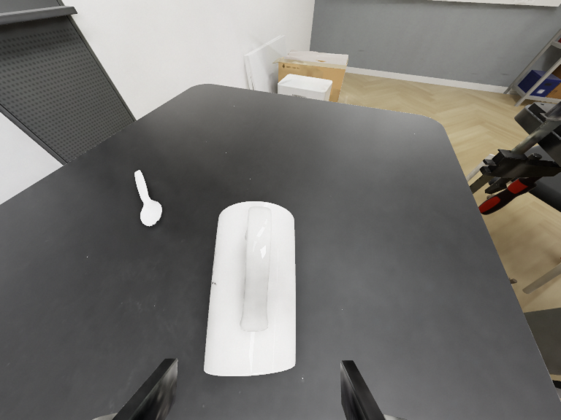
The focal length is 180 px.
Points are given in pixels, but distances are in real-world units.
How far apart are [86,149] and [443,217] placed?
1.055m

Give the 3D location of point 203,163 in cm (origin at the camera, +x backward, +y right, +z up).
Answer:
(-33.6, -14.3, 8.6)

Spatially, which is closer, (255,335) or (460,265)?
(255,335)

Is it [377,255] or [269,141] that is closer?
[377,255]

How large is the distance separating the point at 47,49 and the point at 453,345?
1.081 meters

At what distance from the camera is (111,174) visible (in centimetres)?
31.6

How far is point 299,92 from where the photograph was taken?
1.224m

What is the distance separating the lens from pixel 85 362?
0.166 metres

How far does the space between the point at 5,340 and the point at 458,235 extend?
1.722ft

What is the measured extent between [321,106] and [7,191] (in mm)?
928

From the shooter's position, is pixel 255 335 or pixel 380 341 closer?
pixel 255 335

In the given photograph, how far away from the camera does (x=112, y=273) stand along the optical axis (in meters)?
0.214

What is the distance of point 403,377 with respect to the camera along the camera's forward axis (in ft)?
0.534

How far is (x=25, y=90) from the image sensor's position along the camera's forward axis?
1.656ft

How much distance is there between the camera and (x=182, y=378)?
0.526 ft

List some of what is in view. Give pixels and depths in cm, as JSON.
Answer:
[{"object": "white mug", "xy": [252, 337], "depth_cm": 12.1}, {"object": "white spoon", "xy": [150, 215], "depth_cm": 26.3}]

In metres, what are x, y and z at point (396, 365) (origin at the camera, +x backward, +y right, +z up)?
(-0.167, 0.107, -0.144)

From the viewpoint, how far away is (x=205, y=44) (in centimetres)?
101.6
